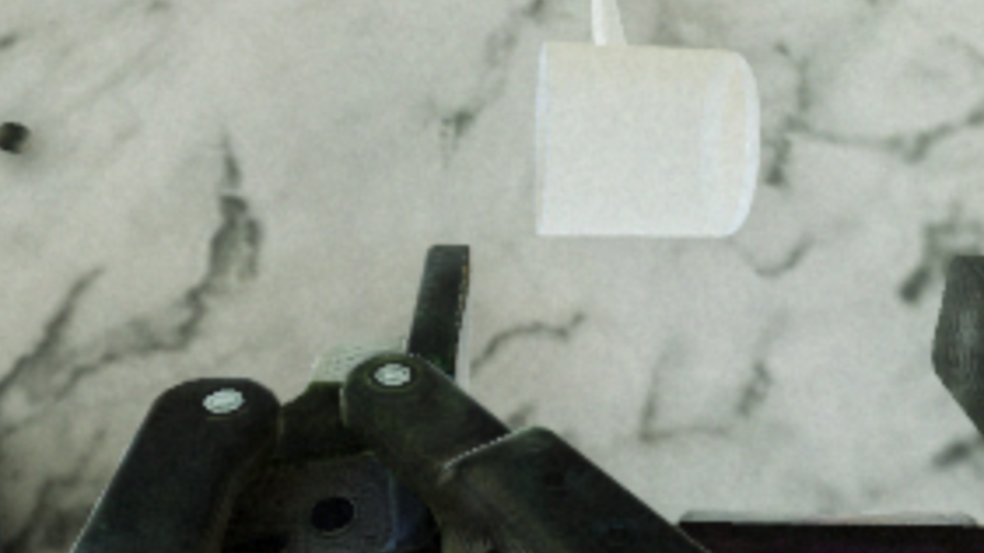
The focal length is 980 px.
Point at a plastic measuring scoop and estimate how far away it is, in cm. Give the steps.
Pixel: (667, 159)
Edges: (539, 81), (755, 85)
Size in pixels = √((755 - 539)² + (85 - 81)²) = 216 px
True size ≈ 4.9 cm
Distance = focal length · true size / size in pixels = 980 · 4.9 / 216 = 22.2 cm
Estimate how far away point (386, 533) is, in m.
0.114
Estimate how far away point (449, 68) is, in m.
0.269
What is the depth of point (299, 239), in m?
0.248
